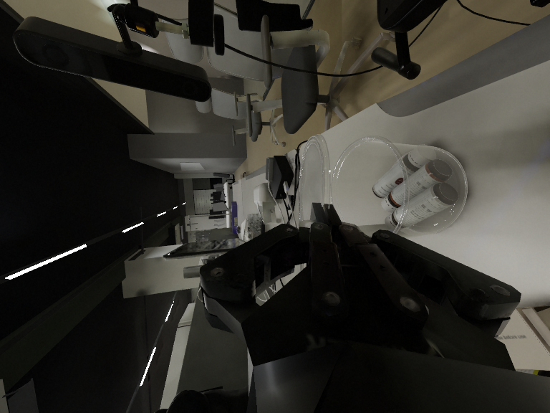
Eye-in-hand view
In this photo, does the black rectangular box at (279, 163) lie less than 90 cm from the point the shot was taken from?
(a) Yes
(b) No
(a) Yes
